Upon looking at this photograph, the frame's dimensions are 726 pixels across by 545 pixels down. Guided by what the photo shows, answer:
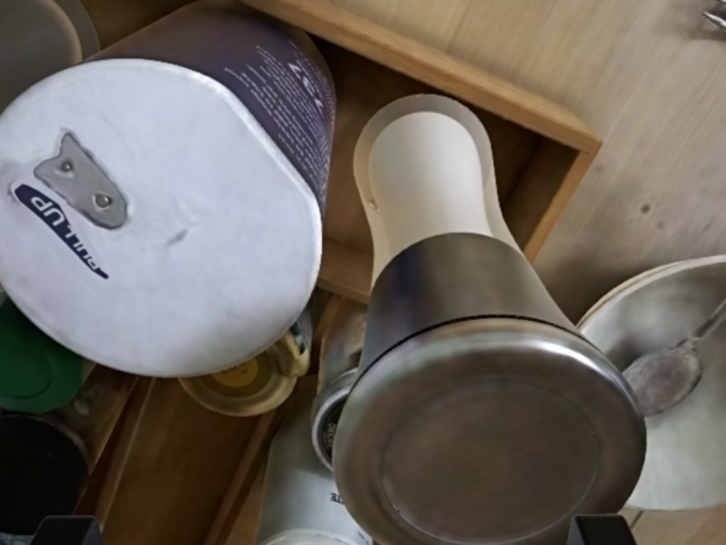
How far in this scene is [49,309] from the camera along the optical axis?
18.1cm

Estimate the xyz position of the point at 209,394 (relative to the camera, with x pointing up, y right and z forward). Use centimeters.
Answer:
(-4.8, -6.0, 27.1)

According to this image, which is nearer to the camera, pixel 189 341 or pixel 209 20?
pixel 189 341

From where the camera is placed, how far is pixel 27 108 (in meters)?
0.157

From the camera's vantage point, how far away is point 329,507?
276 millimetres

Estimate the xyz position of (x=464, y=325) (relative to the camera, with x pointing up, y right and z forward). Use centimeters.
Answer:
(-1.0, 1.9, 13.0)

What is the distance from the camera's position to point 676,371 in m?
0.351

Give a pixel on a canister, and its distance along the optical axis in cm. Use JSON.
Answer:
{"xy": [152, 206], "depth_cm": 16.8}

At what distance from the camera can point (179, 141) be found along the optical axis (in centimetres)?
16.1

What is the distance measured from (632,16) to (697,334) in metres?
0.146

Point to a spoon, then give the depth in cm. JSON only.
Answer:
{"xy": [665, 383], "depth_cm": 35.7}

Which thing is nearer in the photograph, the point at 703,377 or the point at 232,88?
the point at 232,88

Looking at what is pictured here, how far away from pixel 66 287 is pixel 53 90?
5.0 centimetres

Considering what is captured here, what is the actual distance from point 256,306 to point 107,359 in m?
0.045

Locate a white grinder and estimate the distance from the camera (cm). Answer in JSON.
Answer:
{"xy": [411, 150], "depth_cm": 25.0}

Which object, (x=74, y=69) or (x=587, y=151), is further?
(x=587, y=151)

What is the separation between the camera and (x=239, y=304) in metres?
0.180

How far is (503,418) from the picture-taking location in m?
0.135

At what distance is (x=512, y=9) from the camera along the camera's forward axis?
0.288m

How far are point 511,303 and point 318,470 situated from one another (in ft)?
0.584
